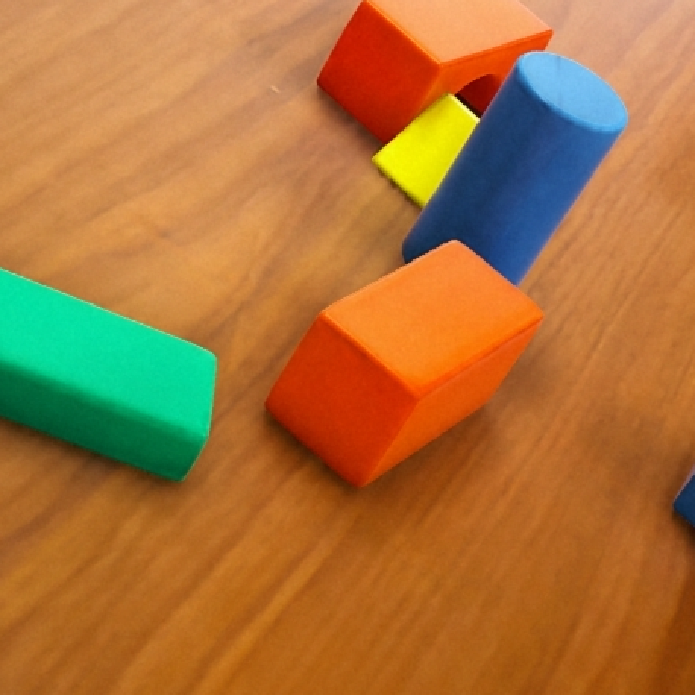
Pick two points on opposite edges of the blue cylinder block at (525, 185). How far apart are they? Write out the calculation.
Actual size ~ 3.0 cm
Edge pixels: (463, 145), (568, 212)
Size in the image = sqrt((568 - 463)**2 + (212 - 145)**2) = 125 px
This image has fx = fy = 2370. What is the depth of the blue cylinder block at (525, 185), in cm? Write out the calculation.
Depth = focal length * actual size / size in the image = 2370 * 3.0 / 125 = 56.9 cm
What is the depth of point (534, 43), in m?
0.648
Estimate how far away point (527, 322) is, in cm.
53.1
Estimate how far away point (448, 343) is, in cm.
50.9
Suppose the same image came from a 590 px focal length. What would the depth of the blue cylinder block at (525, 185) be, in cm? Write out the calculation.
Depth = focal length * actual size / size in the image = 590 * 3.0 / 125 = 14.2 cm
